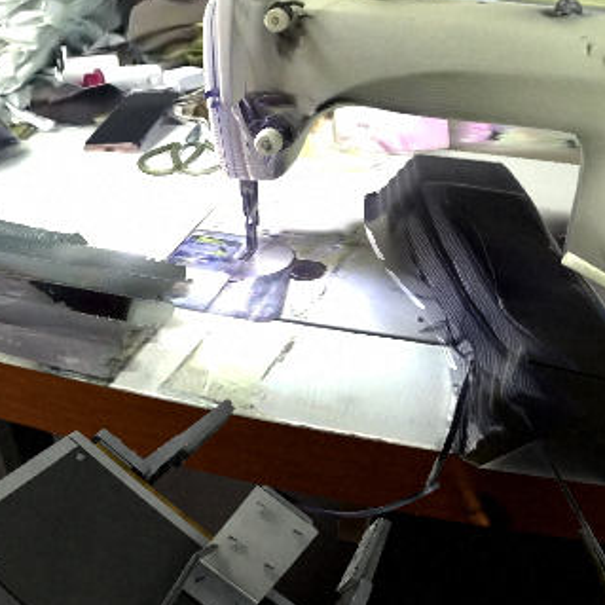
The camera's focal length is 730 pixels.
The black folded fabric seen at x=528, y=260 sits 49.9cm from the camera.
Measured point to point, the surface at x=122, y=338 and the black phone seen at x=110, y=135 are 43.7cm apart.
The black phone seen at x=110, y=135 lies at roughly 86.0cm from the camera.
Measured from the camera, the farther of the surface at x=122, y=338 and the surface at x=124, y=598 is the surface at x=122, y=338.
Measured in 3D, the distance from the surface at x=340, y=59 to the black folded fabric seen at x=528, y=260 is 19.1cm.
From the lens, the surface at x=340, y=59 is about 47.9cm away.
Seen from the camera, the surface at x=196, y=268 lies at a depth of 60.1cm.
